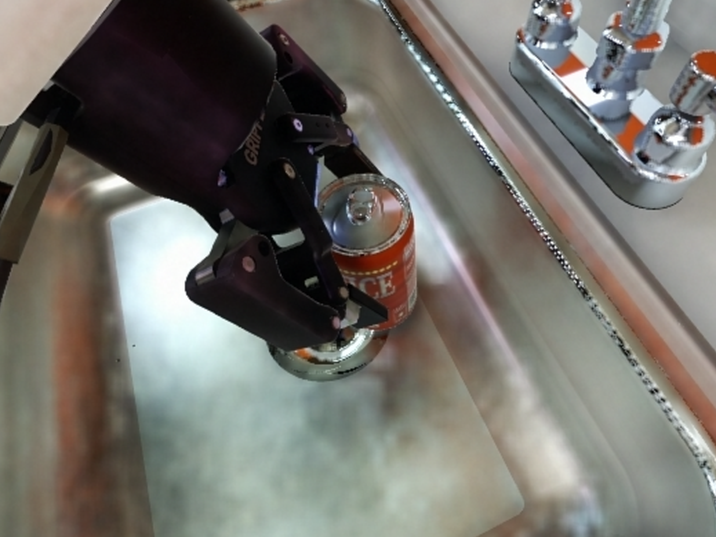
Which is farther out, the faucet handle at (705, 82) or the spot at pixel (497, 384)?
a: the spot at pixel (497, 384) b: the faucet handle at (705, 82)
a
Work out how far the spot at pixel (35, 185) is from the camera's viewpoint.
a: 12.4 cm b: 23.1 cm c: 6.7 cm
a
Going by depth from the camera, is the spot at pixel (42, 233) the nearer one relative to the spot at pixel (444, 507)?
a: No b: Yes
a
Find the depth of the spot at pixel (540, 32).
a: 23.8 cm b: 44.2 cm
a
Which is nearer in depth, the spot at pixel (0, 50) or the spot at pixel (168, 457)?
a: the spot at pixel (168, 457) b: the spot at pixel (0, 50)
b
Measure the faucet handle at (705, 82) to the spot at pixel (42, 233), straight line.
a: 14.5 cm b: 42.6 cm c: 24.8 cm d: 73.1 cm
b
